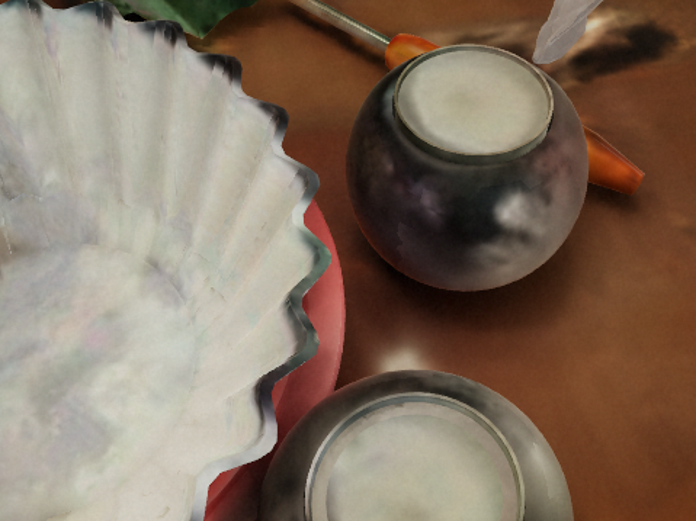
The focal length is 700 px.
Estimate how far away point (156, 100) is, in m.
0.18
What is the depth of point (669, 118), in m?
0.26
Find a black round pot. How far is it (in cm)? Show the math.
Position in the image: (403, 185)
Endpoints: (346, 163), (586, 186)
Size in the image = sqrt((586 - 346)^2 + (186 - 163)^2) = 241 px
Actual size: about 6.5 cm
Distance from the camera = focal length * actual size / size in the image = 700 * 6.5 / 241 = 18.9 cm
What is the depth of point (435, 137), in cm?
17.7
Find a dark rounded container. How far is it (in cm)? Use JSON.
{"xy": [406, 481], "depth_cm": 13.3}
